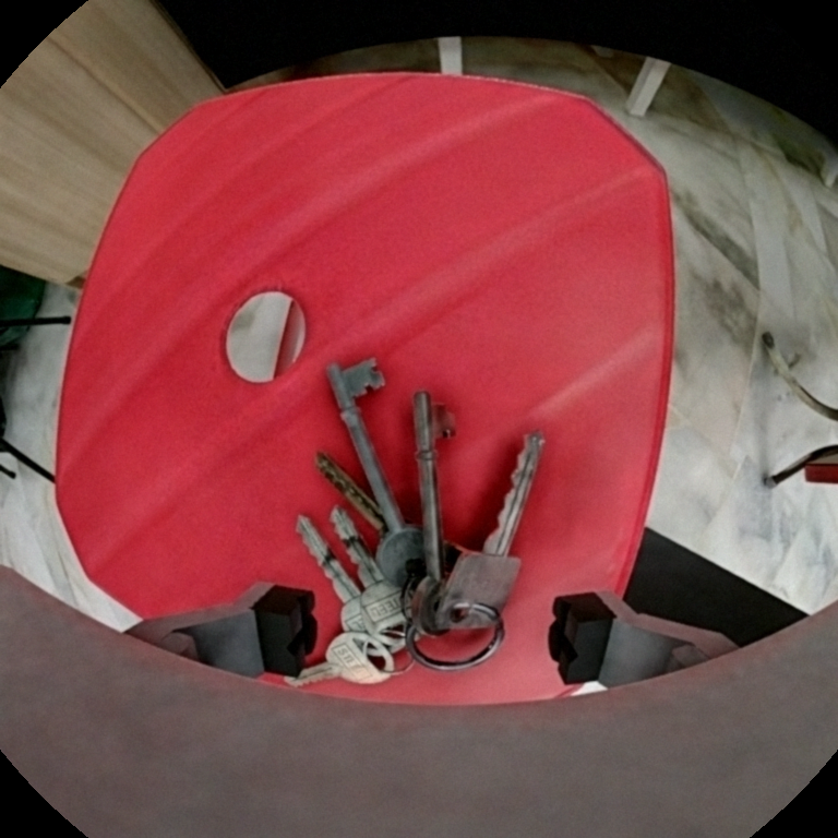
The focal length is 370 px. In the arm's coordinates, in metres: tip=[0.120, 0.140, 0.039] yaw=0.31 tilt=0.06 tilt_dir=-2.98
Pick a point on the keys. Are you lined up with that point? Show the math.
Keys: pixel (435, 589)
Going straight down, the gripper lands at: (437, 593)
Gap right in the picture ≈ 0.000 m
Gap up in the picture ≈ 0.005 m
Picture right, in the arm's axes = (cos(yaw), sin(yaw)) = (cos(0.31), sin(0.31)) = (0.952, 0.305)
Picture up, in the arm's axes = (-sin(yaw), cos(yaw)) = (-0.305, 0.952)
Move = gap right × picture right + gap up × picture up = 0.000 × (0.952, 0.305) + 0.005 × (-0.305, 0.952) = (-0.002, 0.005) m
Goal = tip + move = (0.120, 0.140) + (-0.002, 0.005) = (0.118, 0.145) m
Distance to move = √((-0.002)² + 0.005²) = 0.005 m
Lined up (within 0.02 m)? 0.005 < 0.02, so yes
